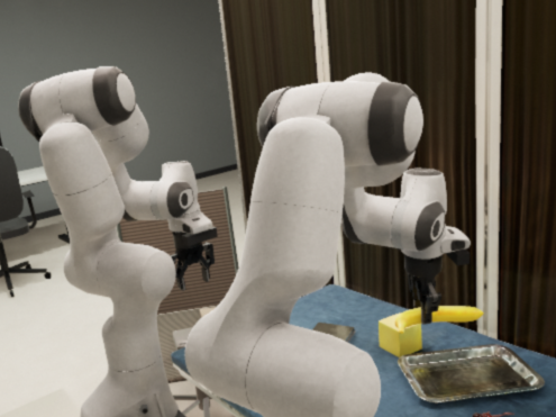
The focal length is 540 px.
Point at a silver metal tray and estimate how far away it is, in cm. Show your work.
Pixel: (457, 365)
Edge pixels: (407, 380), (528, 365)
Size in the image = √((528 − 407)² + (380 − 365)²) = 122 px
Physical size ≈ 25.5 cm
Distance from the camera = focal length × physical size ÷ size in the image = 540 × 25.5 ÷ 122 = 112.9 cm
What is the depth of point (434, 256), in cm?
108.8
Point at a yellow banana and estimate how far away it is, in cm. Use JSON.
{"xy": [449, 315], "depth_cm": 117.0}
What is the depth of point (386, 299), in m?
1.669
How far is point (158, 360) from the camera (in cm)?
109.6
